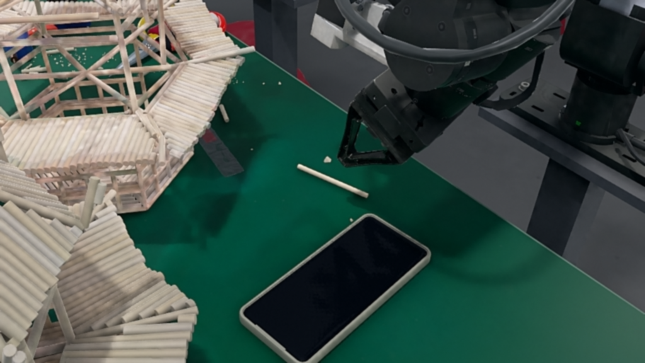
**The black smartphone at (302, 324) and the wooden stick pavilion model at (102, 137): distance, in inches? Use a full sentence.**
In the real scene, the black smartphone at (302, 324) and the wooden stick pavilion model at (102, 137) are separated by 8.3 inches, point to point.

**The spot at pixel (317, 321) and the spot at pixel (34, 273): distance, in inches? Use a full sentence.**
In the real scene, the spot at pixel (317, 321) and the spot at pixel (34, 273) are separated by 10.2 inches, point to point.

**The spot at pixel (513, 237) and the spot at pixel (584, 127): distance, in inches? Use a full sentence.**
In the real scene, the spot at pixel (513, 237) and the spot at pixel (584, 127) are separated by 6.1 inches, point to point.

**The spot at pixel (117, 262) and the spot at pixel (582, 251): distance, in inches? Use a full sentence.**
In the real scene, the spot at pixel (117, 262) and the spot at pixel (582, 251) are separated by 55.2 inches, point to point.

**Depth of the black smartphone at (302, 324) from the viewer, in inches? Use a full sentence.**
Measured from the camera, the black smartphone at (302, 324) is 19.9 inches away.

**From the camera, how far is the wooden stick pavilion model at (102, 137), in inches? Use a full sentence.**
The distance between the lens and the wooden stick pavilion model at (102, 137) is 19.8 inches.

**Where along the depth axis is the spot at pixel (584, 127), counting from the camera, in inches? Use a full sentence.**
Along the camera's viewing axis, the spot at pixel (584, 127) is 26.2 inches out.

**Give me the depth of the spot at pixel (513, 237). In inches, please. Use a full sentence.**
The depth of the spot at pixel (513, 237) is 23.5 inches.

